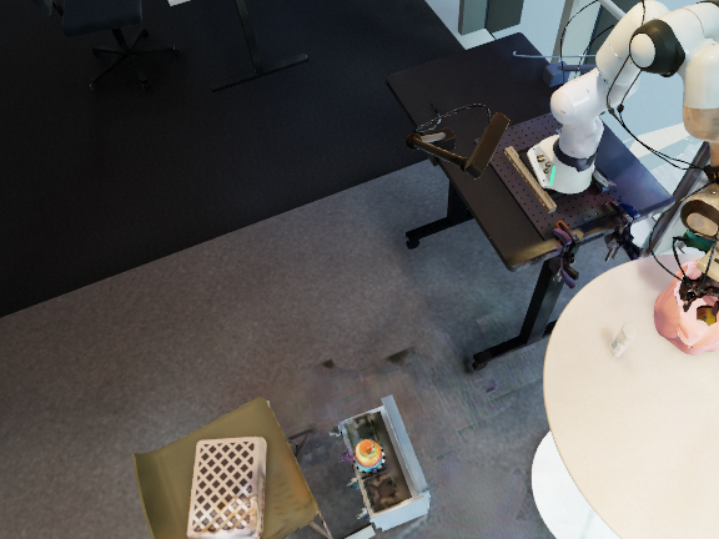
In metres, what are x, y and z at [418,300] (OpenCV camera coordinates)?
(0.294, 0.152, 2.847)

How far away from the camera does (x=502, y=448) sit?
2.44 meters

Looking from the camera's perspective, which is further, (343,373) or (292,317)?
(292,317)

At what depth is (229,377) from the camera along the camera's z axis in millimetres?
2716

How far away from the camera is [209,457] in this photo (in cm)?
174.7

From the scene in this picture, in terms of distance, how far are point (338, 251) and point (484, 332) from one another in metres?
0.86

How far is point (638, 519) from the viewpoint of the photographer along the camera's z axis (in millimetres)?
1306

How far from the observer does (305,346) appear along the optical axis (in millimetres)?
2767

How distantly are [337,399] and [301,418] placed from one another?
179 mm

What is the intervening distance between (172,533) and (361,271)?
62.26 inches

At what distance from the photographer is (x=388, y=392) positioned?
2612 mm

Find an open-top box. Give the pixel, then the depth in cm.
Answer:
(400, 497), 200.7 cm

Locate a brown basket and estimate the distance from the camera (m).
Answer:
[216,484], 1.703 m

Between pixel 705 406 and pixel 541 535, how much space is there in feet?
3.58

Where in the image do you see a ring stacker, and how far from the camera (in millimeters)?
[367, 464], 1985 millimeters

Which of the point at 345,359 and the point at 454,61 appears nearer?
the point at 454,61

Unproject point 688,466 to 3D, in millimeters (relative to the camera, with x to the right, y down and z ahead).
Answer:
(788, 471, 1359)

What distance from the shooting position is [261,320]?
9.389 feet

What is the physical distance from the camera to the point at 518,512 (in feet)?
7.55

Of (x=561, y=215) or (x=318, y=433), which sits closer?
(x=561, y=215)
